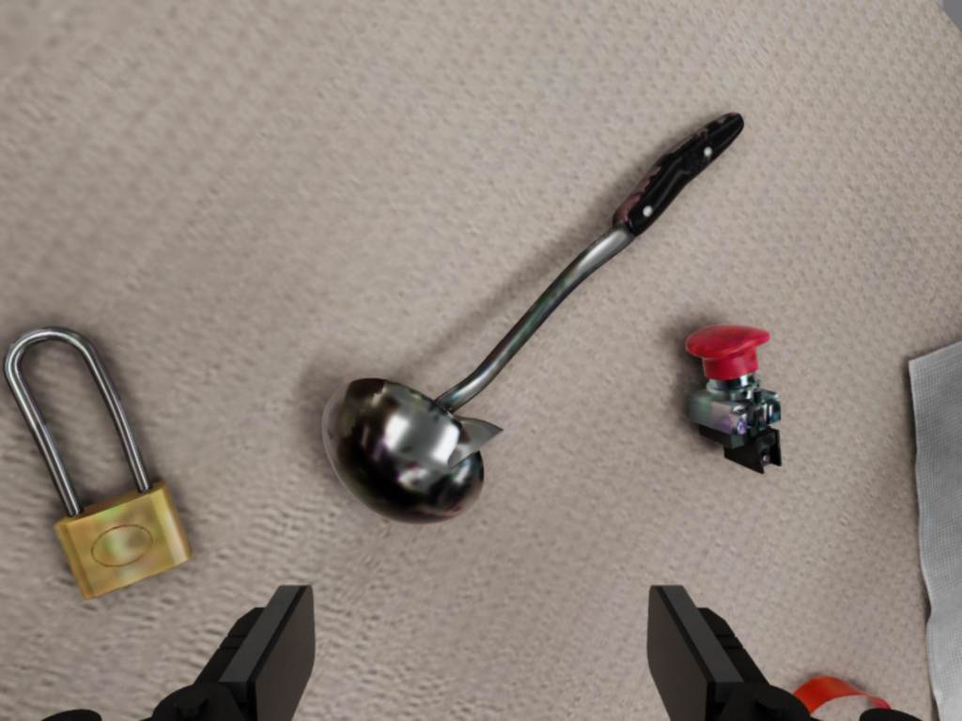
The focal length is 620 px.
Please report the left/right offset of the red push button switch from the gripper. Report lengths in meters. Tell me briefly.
Looks like 0.131 meters to the right.

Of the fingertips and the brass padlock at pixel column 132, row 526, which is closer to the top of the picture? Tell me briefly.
The brass padlock at pixel column 132, row 526 is nearer the top of the picture than the fingertips.

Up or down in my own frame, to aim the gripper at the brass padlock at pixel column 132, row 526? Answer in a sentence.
For pointing at the brass padlock at pixel column 132, row 526, the required vertical shift in the gripper frame is down.

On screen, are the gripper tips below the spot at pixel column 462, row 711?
No.

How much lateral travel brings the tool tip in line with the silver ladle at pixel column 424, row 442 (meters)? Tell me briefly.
Roughly 0.022 meters to the left.

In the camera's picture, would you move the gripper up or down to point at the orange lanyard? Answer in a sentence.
I'd say down.

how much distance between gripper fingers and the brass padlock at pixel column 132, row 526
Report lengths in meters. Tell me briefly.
My estimate: 0.153 meters.

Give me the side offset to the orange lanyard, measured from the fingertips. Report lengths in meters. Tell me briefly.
Just about 0.207 meters to the right.

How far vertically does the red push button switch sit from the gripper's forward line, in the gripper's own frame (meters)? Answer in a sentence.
Shift 0.009 meters up to line up.

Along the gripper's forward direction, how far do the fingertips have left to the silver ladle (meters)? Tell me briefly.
0.086 meters or so.

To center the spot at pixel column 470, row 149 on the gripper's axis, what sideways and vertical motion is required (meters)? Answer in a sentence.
You'd go 0.005 meters to the left and 0.135 meters up.

